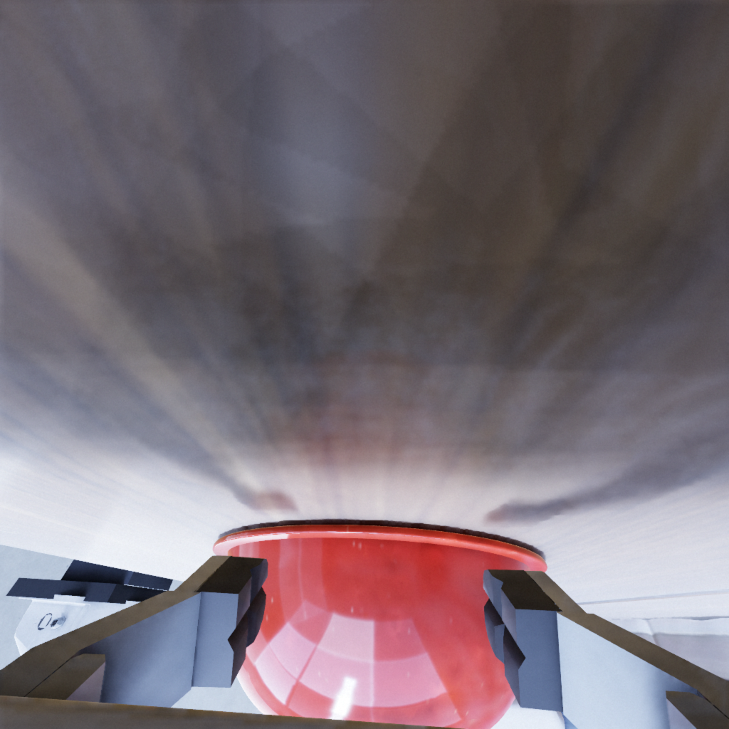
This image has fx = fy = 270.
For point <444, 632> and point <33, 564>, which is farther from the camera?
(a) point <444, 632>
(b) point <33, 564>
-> (b) point <33, 564>
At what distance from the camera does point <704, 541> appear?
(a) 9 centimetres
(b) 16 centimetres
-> (a) 9 centimetres
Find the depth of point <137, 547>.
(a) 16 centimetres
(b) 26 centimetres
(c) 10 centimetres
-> (a) 16 centimetres
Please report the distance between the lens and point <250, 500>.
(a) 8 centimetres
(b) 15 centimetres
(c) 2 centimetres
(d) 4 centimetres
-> (a) 8 centimetres
